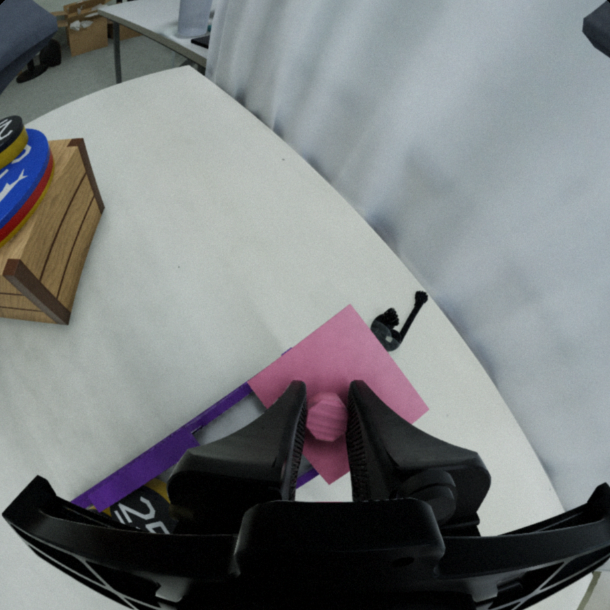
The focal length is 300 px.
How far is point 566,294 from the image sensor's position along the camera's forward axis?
0.692 feet

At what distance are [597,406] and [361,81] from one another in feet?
1.41

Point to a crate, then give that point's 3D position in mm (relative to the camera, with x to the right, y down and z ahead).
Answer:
(31,272), at (-189, -25, 147)

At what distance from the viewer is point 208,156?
32.9cm

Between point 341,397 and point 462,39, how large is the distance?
28.5 centimetres

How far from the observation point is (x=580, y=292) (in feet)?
0.64

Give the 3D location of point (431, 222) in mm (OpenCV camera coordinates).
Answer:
(136, -90, 295)

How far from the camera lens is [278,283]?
0.943ft

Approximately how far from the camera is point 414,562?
0.83 inches

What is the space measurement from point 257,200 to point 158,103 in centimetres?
25.6

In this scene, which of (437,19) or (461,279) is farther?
(461,279)

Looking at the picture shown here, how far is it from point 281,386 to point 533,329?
0.28 m

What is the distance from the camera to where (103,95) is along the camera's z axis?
33.2 centimetres

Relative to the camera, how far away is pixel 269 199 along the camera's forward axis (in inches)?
12.84

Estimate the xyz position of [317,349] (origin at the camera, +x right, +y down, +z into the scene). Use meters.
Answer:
(0.006, 0.020, 0.131)

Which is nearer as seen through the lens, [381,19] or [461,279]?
[381,19]

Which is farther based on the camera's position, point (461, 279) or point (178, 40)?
point (178, 40)

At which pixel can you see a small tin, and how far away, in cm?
[15, 145], 12.5 cm

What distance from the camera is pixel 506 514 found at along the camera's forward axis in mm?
255
